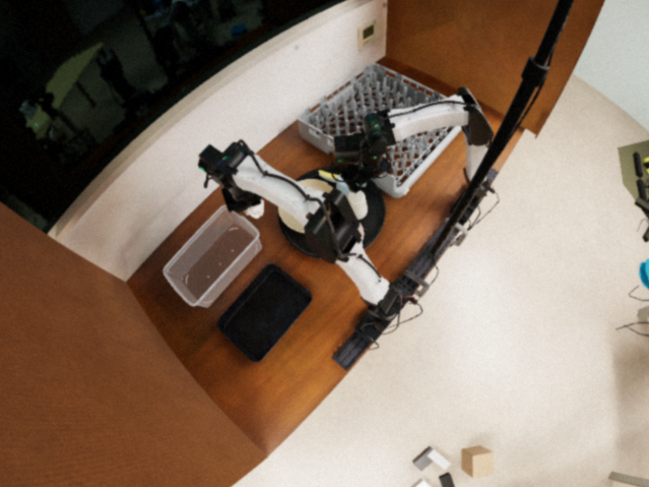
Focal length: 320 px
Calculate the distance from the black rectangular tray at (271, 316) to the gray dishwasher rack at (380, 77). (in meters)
1.132 m

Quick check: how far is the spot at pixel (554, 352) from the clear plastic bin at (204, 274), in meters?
1.854 m

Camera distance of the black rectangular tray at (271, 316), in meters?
0.939 m

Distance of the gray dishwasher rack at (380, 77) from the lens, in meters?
1.304 m

